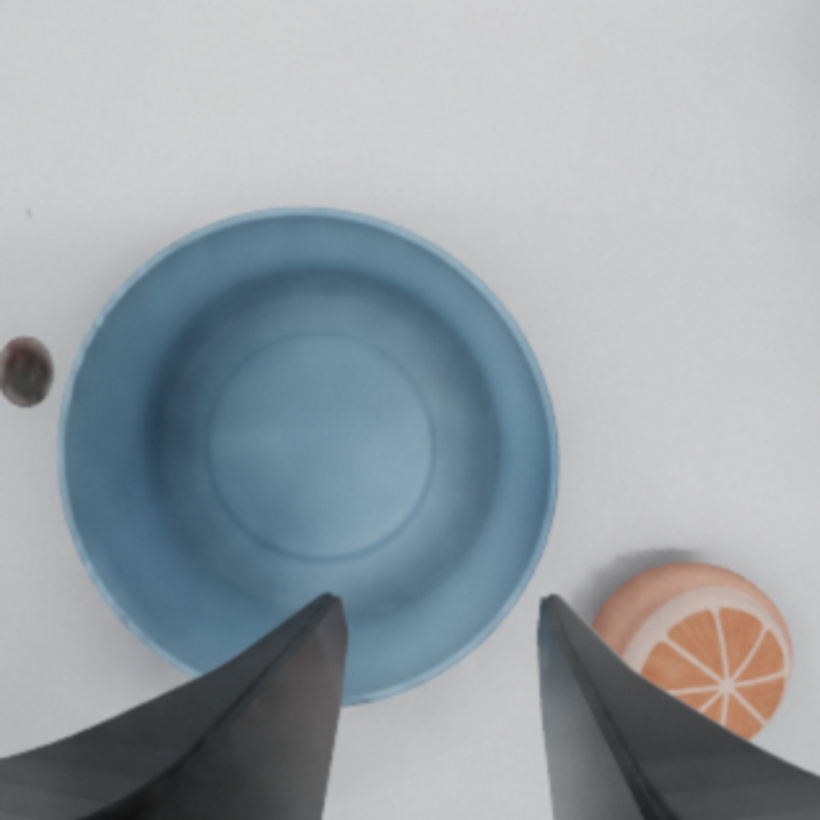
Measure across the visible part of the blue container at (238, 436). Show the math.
Real span ~ 11.2 cm
Edge pixels: (62, 400), (555, 502)
Span in the image = sqrt((555 - 62)**2 + (502 - 400)**2) = 503 px
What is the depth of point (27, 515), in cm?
21.3
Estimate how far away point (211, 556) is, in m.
0.215
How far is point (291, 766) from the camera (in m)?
0.087
